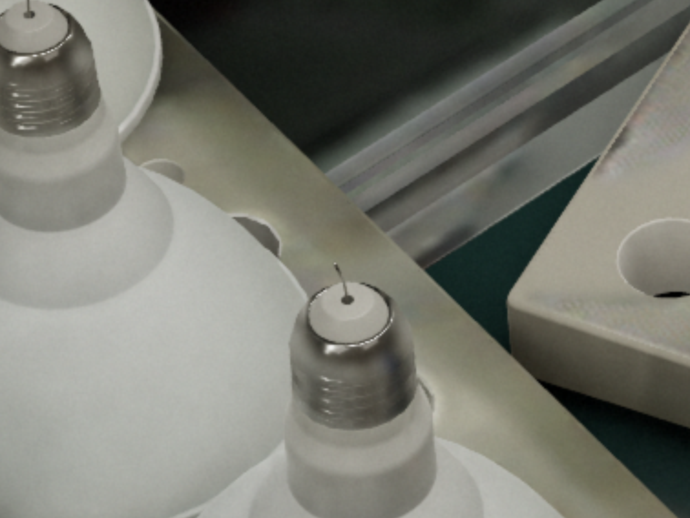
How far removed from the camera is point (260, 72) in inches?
40.09

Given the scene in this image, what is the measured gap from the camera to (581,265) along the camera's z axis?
2.946 ft

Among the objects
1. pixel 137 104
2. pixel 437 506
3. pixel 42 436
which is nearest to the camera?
pixel 437 506

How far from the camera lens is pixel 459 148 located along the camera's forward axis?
38.31 inches

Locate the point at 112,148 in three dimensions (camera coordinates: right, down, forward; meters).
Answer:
(-0.055, -0.026, 0.817)

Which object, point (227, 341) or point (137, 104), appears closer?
point (227, 341)

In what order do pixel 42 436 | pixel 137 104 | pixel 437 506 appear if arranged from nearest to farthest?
1. pixel 437 506
2. pixel 42 436
3. pixel 137 104

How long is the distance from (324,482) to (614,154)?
0.21m

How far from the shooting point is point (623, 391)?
2.928ft

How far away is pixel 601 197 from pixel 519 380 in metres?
0.07

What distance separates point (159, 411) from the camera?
0.83m

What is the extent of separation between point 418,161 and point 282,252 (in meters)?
0.08

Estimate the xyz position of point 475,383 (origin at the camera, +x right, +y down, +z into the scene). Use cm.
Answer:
(3.3, 3.2, 87.1)

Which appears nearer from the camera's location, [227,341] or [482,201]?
[227,341]

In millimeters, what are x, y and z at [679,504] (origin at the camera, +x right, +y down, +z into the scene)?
(87, 64, 885)

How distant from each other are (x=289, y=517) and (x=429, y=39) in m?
0.29

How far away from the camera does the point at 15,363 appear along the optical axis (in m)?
0.83

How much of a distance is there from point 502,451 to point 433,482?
0.10 m

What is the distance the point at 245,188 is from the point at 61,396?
12.0 cm

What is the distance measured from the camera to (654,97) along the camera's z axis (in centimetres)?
93.7

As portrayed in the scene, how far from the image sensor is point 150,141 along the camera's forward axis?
0.94m

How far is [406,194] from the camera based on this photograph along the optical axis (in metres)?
0.97
